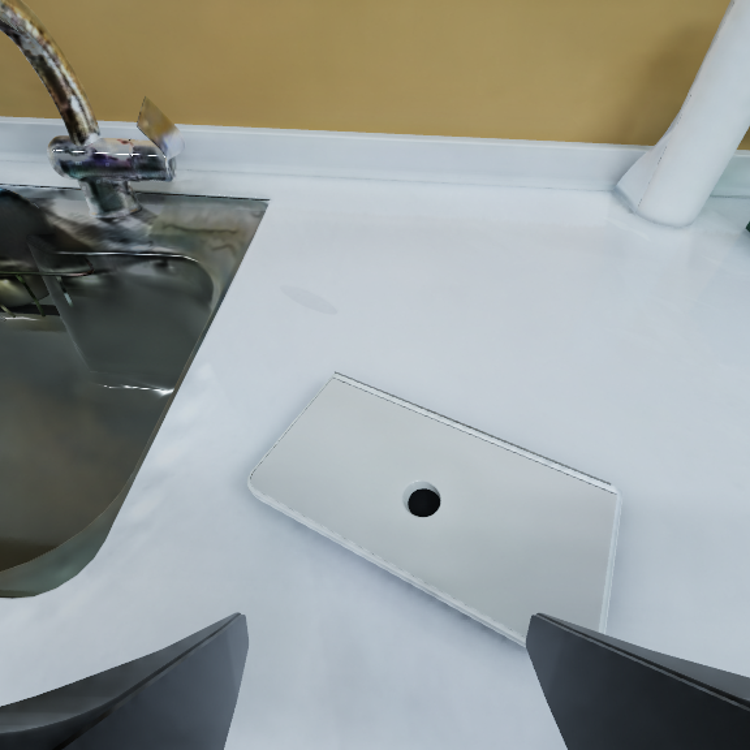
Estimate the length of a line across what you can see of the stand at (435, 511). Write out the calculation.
Real span ≈ 17.7 cm
Edge pixels: (273, 445), (611, 583)
Apparent span = sqrt((611 - 273)^2 + (583 - 445)^2) = 365 px
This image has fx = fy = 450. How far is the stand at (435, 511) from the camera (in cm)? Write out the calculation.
Distance from the camera = focal length * real span / apparent span = 450 * 17.7 / 365 = 21.8 cm
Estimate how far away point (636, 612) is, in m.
0.22
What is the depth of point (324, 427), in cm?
26.2
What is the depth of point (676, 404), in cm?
31.5
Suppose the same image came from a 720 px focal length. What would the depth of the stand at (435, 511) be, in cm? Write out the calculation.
Distance from the camera = focal length * real span / apparent span = 720 * 17.7 / 365 = 34.9 cm
